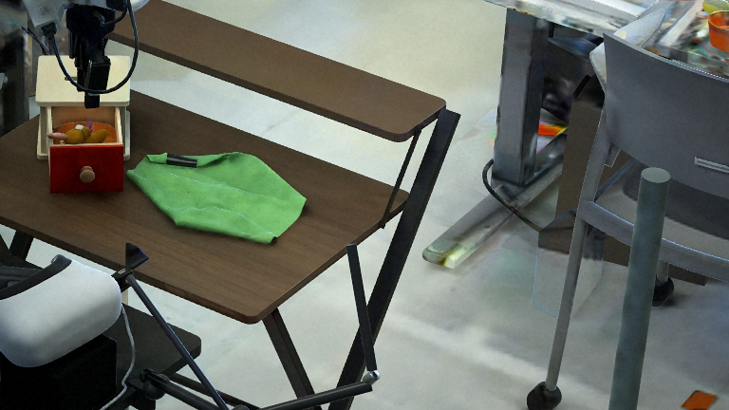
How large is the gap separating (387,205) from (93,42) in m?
0.573

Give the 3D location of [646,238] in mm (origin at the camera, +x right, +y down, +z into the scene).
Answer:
(244, 29, 2472)

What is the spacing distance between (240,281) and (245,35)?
567 mm

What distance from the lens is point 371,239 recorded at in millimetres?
5752

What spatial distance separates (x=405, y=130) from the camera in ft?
14.620

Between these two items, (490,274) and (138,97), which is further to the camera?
(490,274)

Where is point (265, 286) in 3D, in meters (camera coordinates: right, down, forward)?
(-0.149, 0.122, 4.291)

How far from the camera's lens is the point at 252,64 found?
181.92 inches

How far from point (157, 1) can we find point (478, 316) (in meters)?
1.085

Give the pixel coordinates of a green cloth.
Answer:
(260,201)

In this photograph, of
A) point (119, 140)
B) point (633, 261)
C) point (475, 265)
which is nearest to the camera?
point (633, 261)

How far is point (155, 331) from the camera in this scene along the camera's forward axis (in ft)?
13.349

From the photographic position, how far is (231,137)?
183.91 inches

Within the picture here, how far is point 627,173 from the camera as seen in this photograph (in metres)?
5.142

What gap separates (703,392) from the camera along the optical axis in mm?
5354

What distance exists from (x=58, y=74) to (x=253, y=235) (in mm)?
454

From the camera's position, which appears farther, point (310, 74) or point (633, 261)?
point (310, 74)

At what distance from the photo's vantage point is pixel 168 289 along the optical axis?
4.289 m
